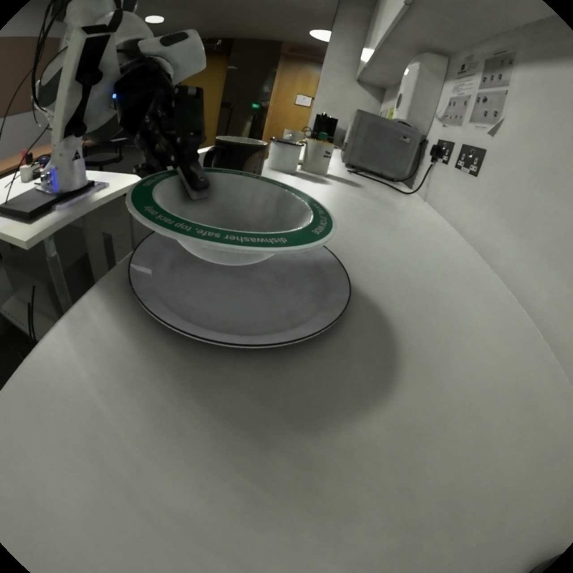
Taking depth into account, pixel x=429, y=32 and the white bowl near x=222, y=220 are 107.3 centimeters apart.
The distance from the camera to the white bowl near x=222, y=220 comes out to 24.7 centimeters.
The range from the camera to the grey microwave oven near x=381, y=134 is 88.8 centimeters.
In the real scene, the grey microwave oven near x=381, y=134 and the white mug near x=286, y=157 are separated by 54.7 centimeters, point to point.
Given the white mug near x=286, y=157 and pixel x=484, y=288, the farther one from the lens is the white mug near x=286, y=157.
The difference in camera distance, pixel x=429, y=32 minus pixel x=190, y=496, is 44.7 centimeters.
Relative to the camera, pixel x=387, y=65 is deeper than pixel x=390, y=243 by 71.8 centimeters.
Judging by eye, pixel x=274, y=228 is 24.0 centimeters from the camera.
